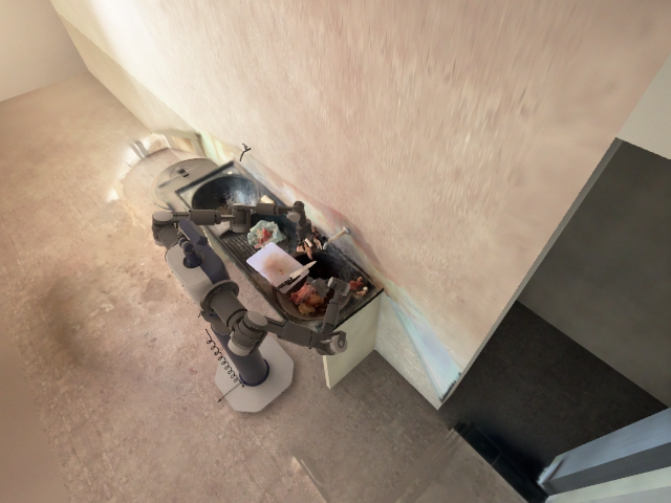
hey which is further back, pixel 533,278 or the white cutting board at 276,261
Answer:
pixel 533,278
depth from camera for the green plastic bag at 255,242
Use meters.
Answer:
2.36
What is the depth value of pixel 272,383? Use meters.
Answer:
2.55
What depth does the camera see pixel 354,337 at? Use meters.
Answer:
2.26
